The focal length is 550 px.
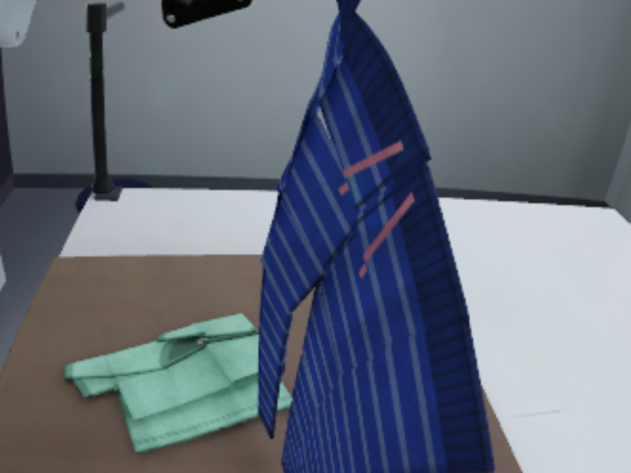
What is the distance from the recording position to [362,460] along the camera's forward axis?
0.324 meters

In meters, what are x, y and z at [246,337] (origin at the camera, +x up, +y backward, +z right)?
(-0.165, -0.891, -0.115)

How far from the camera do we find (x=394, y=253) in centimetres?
28.2

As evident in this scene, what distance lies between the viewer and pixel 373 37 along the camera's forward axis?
263mm

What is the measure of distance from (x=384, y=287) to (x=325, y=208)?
0.078 meters

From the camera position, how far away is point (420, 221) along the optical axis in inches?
10.10

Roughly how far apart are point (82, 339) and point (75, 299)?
11.7 centimetres

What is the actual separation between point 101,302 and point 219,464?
0.418 m

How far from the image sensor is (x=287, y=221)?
15.78 inches

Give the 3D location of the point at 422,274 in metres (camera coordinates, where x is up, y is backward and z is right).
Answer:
(-0.018, -0.259, 0.051)

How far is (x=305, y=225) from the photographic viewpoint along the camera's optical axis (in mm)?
380

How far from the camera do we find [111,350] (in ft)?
2.810

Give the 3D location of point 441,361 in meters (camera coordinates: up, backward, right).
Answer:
(-0.058, -0.247, 0.058)

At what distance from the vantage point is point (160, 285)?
1025 mm

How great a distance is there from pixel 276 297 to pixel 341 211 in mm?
144

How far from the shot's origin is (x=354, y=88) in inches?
11.51
